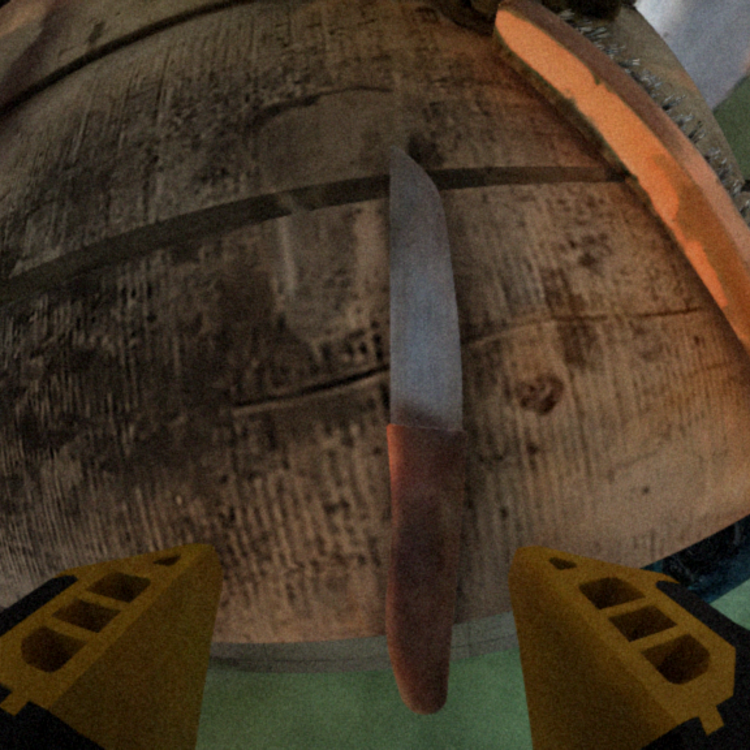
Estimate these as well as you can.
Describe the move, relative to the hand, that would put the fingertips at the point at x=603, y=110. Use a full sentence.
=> To bring the fingertips to the point at x=603, y=110, the gripper must move 8.2 centimetres to the right, 12.0 centimetres up and 6.7 centimetres forward.
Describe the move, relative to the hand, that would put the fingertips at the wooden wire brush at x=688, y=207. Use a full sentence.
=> To bring the fingertips to the wooden wire brush, the gripper must move 10.7 centimetres to the right, 9.0 centimetres up and 4.8 centimetres forward.
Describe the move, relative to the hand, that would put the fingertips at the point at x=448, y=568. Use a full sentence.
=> To bring the fingertips to the point at x=448, y=568, the gripper must move 2.3 centimetres to the right, 1.1 centimetres down and 0.7 centimetres forward.
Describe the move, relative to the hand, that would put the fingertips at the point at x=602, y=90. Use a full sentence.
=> To bring the fingertips to the point at x=602, y=90, the gripper must move 7.9 centimetres to the right, 12.6 centimetres up and 6.3 centimetres forward.
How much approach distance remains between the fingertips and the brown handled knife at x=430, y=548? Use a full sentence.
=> The brown handled knife lies ahead of the gripper tips, along the gripper axis, by 1.0 centimetres.
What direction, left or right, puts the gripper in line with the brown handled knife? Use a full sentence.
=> Relative to my fingers, the brown handled knife is on my right.
